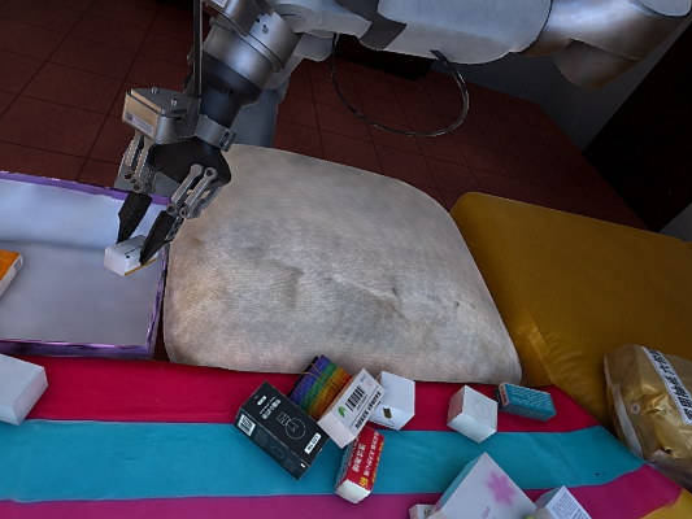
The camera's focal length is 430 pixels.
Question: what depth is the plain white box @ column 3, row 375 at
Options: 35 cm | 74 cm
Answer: 35 cm

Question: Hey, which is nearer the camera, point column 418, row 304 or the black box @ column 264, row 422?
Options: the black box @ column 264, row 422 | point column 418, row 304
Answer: the black box @ column 264, row 422

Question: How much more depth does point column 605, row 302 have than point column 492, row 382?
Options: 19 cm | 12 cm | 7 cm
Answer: 19 cm

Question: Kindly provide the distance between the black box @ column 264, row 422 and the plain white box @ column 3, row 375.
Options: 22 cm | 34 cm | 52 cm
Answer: 22 cm

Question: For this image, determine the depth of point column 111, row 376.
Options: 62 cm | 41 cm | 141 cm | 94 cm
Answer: 41 cm

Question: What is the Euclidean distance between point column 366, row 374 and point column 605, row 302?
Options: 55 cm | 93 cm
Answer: 55 cm

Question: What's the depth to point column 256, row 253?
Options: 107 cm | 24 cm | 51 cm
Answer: 51 cm

